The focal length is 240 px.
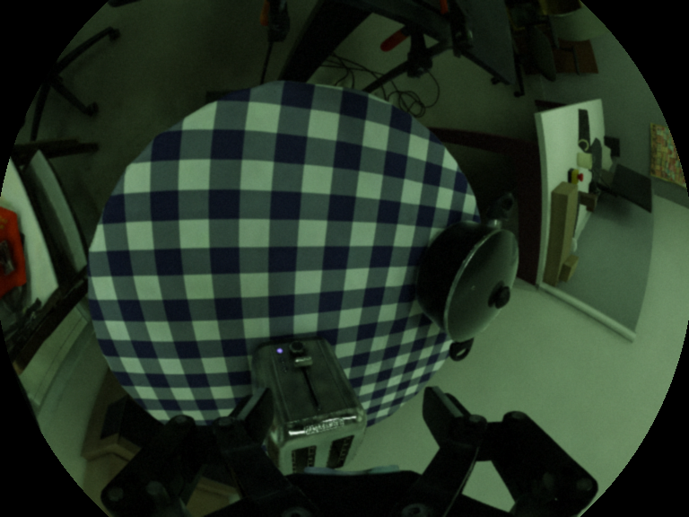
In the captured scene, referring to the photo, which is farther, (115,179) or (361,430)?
(115,179)

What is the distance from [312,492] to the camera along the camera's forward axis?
0.146 feet

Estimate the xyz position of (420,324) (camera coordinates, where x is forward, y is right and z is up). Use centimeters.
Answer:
(54.2, 18.1, -15.7)

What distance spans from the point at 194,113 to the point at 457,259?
453mm

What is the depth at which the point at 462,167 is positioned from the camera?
54.83 inches

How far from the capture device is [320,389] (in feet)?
1.011

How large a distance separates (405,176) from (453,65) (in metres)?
1.454

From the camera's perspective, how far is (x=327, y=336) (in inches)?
17.21

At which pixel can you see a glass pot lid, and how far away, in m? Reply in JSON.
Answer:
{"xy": [487, 280], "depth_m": 0.373}

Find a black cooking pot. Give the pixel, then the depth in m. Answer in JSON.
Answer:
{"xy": [429, 296], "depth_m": 0.424}

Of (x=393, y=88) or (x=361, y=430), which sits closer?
(x=361, y=430)

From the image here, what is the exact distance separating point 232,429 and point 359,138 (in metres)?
0.366

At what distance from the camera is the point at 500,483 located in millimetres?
378

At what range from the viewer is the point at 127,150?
25.77 inches

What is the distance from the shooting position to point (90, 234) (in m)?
0.669

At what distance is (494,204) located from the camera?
35.4 centimetres

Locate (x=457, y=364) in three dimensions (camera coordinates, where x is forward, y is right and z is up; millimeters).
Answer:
(808, 440, -415)

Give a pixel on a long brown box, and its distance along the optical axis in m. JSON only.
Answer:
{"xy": [564, 221], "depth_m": 0.656}

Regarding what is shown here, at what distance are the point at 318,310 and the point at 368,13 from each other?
51.2 cm

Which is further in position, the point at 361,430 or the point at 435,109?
the point at 435,109
